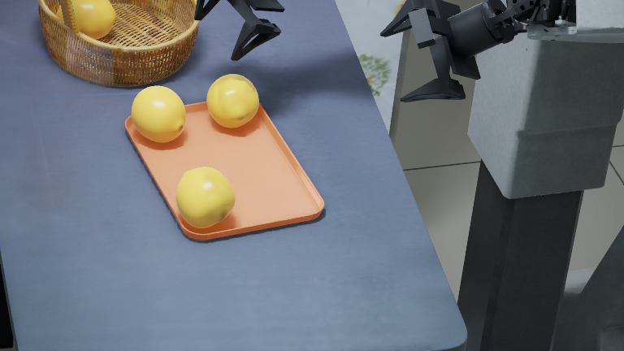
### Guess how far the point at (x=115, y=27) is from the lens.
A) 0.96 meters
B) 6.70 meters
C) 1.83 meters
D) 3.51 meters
D

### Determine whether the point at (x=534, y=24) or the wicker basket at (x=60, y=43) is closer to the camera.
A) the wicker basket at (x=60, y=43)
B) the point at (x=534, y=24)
B

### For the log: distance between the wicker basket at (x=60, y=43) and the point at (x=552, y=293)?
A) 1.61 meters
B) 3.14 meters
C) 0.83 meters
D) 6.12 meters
C

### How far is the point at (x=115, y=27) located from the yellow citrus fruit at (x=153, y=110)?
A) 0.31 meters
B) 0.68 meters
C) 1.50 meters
A

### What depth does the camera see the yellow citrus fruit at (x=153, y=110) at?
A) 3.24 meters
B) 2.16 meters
A

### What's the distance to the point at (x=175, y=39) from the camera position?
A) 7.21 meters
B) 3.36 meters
B

